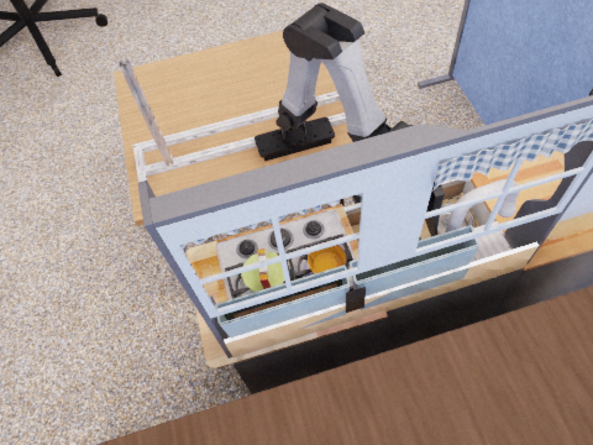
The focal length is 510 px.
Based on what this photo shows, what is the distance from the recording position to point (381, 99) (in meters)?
2.103

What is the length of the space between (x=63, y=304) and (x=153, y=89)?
798 mm

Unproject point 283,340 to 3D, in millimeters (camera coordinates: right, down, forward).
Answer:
(-26, 241, 1036)

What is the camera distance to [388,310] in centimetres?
107.6

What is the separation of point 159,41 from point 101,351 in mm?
1487

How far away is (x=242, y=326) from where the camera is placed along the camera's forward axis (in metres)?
0.931

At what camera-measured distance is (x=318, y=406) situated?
834mm

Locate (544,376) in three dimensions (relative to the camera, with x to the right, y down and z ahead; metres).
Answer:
(0.408, 0.253, 0.831)

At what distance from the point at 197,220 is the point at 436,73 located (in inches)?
71.53

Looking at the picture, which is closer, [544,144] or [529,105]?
[544,144]

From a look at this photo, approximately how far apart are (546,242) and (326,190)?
2.327 feet

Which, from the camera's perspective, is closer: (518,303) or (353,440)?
(353,440)

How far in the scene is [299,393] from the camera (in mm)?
846

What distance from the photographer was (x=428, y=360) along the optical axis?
85.9cm

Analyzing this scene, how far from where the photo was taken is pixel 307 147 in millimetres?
1303

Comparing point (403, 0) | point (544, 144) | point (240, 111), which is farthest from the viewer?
point (403, 0)

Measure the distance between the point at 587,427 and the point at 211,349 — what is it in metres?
0.684

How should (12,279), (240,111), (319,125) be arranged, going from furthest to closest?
1. (12,279)
2. (240,111)
3. (319,125)

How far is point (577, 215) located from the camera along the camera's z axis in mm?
1037

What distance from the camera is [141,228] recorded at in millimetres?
1857

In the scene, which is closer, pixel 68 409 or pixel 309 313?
pixel 309 313

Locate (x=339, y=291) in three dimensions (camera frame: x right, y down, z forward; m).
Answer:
(0.078, 0.125, 0.922)

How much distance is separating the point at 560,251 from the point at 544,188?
0.169 m
